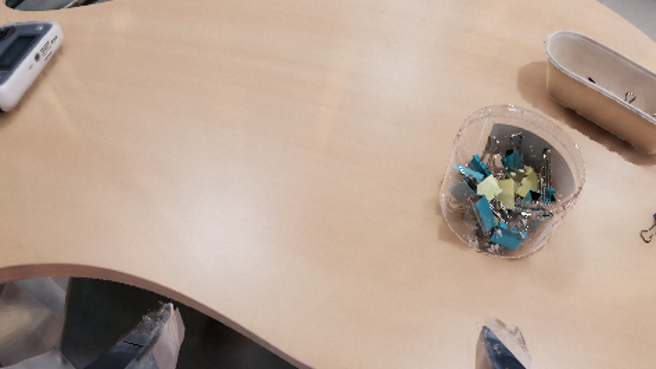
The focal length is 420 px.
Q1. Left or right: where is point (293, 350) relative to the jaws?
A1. Left

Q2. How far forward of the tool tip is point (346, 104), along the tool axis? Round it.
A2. Around 0.32 metres

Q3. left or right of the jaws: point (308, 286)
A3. Left

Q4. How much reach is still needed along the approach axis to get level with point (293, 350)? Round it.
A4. Around 0.10 metres

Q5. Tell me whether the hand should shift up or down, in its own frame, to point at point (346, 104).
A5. Down

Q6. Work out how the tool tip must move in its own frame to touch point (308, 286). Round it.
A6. 0.02 metres left / 0.10 metres down / 0.14 metres forward

